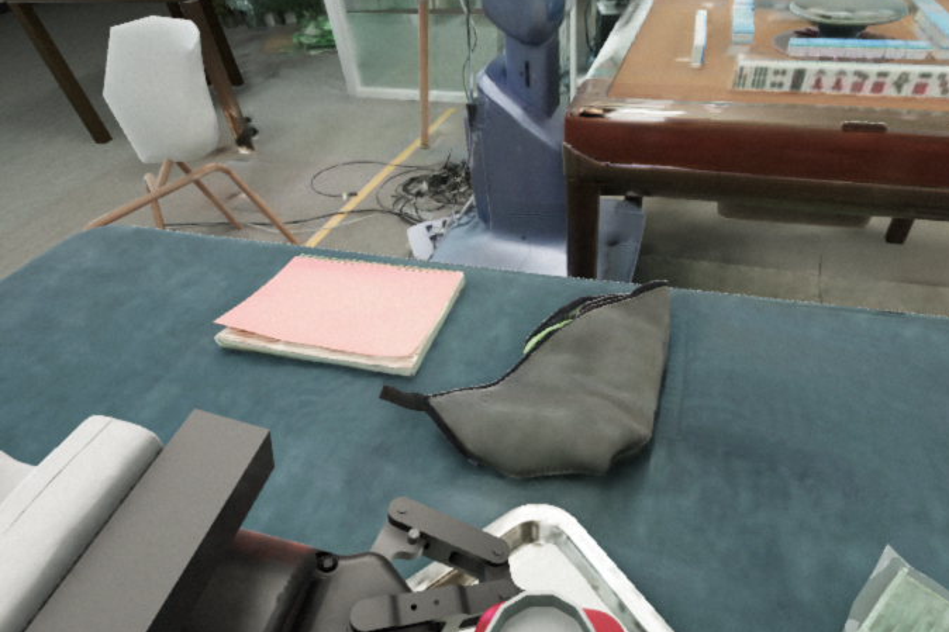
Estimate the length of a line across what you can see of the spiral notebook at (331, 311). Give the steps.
True span ≈ 21.4 cm
Edge pixels: (243, 302), (442, 324)
Span in pixels = √((442 - 243)² + (324 - 302)²) = 200 px
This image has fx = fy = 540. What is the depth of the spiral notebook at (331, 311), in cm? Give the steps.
Distance = focal length · true span / span in pixels = 540 · 21.4 / 200 = 57.8 cm
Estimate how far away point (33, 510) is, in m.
0.139
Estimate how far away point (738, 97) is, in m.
0.980
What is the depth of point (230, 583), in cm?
18.7
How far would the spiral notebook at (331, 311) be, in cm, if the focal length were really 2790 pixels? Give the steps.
Distance = focal length · true span / span in pixels = 2790 · 21.4 / 200 = 298.5 cm
